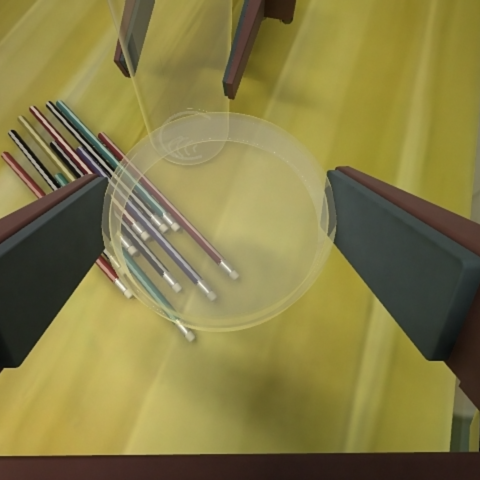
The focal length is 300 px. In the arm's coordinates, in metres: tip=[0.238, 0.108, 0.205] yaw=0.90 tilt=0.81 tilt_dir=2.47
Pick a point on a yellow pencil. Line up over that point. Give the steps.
Yellow pencil: at (64, 171)
Where the gripper would land: (219, 280)
Error right in the picture ≈ -0.131 m
Error up in the picture ≈ 0.096 m
Picture right, in the arm's axes = (cos(yaw), sin(yaw)) = (cos(0.90), sin(0.90)) = (0.622, 0.783)
Picture up, in the arm's axes = (-sin(yaw), cos(yaw)) = (-0.783, 0.622)
Move = error right × picture right + error up × picture up = -0.131 × (0.622, 0.783) + 0.096 × (-0.783, 0.622) = (-0.157, -0.043) m
New position = tip + move = (0.238, 0.108) + (-0.157, -0.043) = (0.081, 0.065) m
Length of the move = √((-0.157)² + (-0.043)²) = 0.163 m
Lined up before moving (within 0.02 m)? 0.163 ≥ 0.02, so no
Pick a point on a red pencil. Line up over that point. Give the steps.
Red pencil: at (24, 178)
Where the gripper would land: (219, 280)
Error right in the picture ≈ -0.165 m
Error up in the picture ≈ 0.091 m
Picture right, in the arm's axes = (cos(yaw), sin(yaw)) = (cos(0.90), sin(0.90)) = (0.622, 0.783)
Picture up, in the arm's axes = (-sin(yaw), cos(yaw)) = (-0.783, 0.622)
Move = error right × picture right + error up × picture up = -0.165 × (0.622, 0.783) + 0.091 × (-0.783, 0.622) = (-0.174, -0.073) m
New position = tip + move = (0.238, 0.108) + (-0.174, -0.073) = (0.064, 0.035) m
Length of the move = √((-0.174)² + (-0.073)²) = 0.189 m
Lined up before moving (within 0.02 m)? 0.189 ≥ 0.02, so no
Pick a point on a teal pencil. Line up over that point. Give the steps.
Teal pencil: at (98, 147)
Where the gripper would land: (219, 280)
Error right in the picture ≈ -0.106 m
Error up in the picture ≈ 0.122 m
Picture right, in the arm's axes = (cos(yaw), sin(yaw)) = (cos(0.90), sin(0.90)) = (0.622, 0.783)
Picture up, in the arm's axes = (-sin(yaw), cos(yaw)) = (-0.783, 0.622)
Move = error right × picture right + error up × picture up = -0.106 × (0.622, 0.783) + 0.122 × (-0.783, 0.622) = (-0.161, -0.007) m
New position = tip + move = (0.238, 0.108) + (-0.161, -0.007) = (0.077, 0.101) m
Length of the move = √((-0.161)² + (-0.007)²) = 0.161 m
Lined up before moving (within 0.02 m)? 0.161 ≥ 0.02, so no
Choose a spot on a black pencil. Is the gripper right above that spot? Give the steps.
Black pencil: at (38, 167)
Where the gripper would land: (219, 280)
Error right in the picture ≈ -0.155 m
Error up in the picture ≈ 0.102 m
Picture right, in the arm's axes = (cos(yaw), sin(yaw)) = (cos(0.90), sin(0.90)) = (0.622, 0.783)
Picture up, in the arm's axes = (-sin(yaw), cos(yaw)) = (-0.783, 0.622)
Move = error right × picture right + error up × picture up = -0.155 × (0.622, 0.783) + 0.102 × (-0.783, 0.622) = (-0.176, -0.058) m
New position = tip + move = (0.238, 0.108) + (-0.176, -0.058) = (0.062, 0.050) m
Length of the move = √((-0.176)² + (-0.058)²) = 0.185 m
Lined up (within 0.02 m)? 0.185 ≥ 0.02, so no
